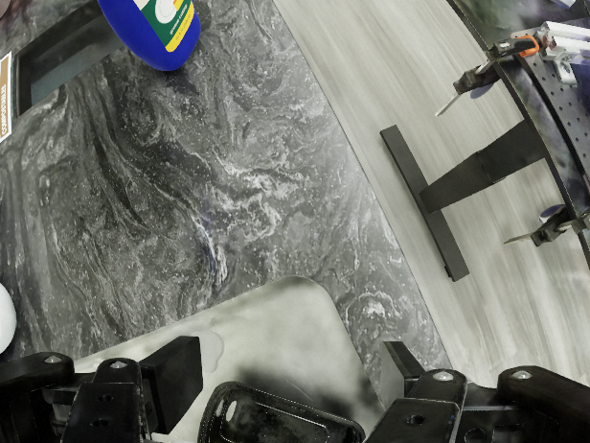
Would you say pixel <71, 325> sits under 70 cm away from the camera? True or false? Answer: true
Order pixel <324, 275> and pixel <405, 173> by distance to the camera: which is closest? Answer: pixel <324, 275>
Give an estimate of the distance between pixel <26, 103> and pixel <540, 234>. Report lengths in cm. Number only. Answer: 84.1
I'd like the distance from the camera to pixel <579, 167>. Report lengths in cm. Number only. Answer: 37.0
Between pixel <144, 35> and pixel <26, 103>, which is at greater depth? Answer: pixel <26, 103>
Depth reading at pixel <540, 234> in cm? Number only. Answer: 43.3
dist pixel <579, 167> to pixel <324, 275> in cm? Number only. Answer: 39.7
